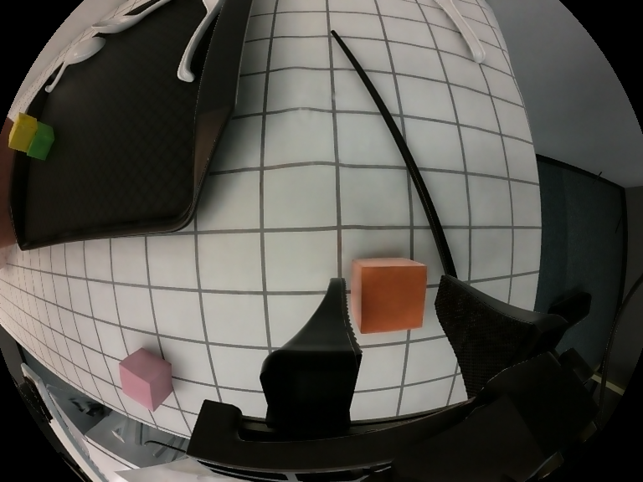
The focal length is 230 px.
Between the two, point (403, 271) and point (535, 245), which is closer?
point (403, 271)

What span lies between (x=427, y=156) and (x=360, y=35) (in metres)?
0.119

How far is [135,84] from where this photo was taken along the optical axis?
0.439 ft

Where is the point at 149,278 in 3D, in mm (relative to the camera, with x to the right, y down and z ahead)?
(-131, 28, 142)

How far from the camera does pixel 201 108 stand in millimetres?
108

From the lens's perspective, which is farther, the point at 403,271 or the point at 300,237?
the point at 300,237

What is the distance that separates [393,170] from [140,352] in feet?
0.789

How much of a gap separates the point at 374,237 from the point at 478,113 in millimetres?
140

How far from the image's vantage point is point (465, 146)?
5.58 inches

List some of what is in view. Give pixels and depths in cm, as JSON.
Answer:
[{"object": "white spoon", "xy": [209, 17], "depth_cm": 11.9}, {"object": "orange cube", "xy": [378, 299], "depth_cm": 10.9}, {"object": "pink cube", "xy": [155, 379], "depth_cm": 11.9}]

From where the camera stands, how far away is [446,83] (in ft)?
0.458

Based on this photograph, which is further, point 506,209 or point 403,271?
point 506,209

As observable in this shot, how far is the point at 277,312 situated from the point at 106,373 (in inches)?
8.90

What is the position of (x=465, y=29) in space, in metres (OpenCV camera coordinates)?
(0.140, -0.205, 0.128)

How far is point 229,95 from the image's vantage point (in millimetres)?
108

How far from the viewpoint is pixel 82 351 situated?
0.473ft

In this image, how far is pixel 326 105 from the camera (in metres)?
0.140

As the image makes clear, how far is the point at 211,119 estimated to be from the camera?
0.110 m
